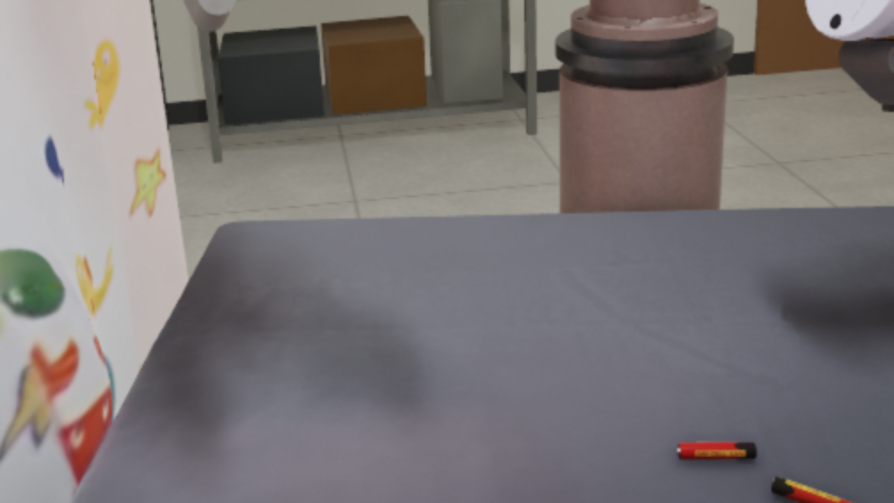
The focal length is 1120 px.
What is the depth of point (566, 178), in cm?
110.5
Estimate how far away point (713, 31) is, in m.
1.029
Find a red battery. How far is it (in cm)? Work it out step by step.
Position in the image: (718, 452)
Opposite edges: (677, 451), (757, 451)
Span in the image = 757 − 677 = 80 px
Actual span ≈ 4.6 cm
Distance = focal length × actual span ÷ span in the image = 1120 × 4.6 ÷ 80 = 64.4 cm
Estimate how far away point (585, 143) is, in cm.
106.2
